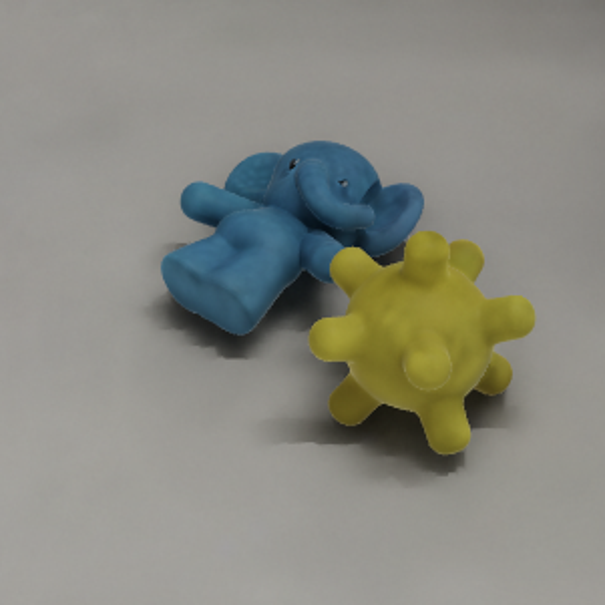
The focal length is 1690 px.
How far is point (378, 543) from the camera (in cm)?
53.9
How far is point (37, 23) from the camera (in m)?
0.768
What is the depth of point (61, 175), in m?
0.689
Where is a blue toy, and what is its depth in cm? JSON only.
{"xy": [268, 248], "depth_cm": 59.9}
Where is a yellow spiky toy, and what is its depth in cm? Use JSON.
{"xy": [411, 340], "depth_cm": 53.5}
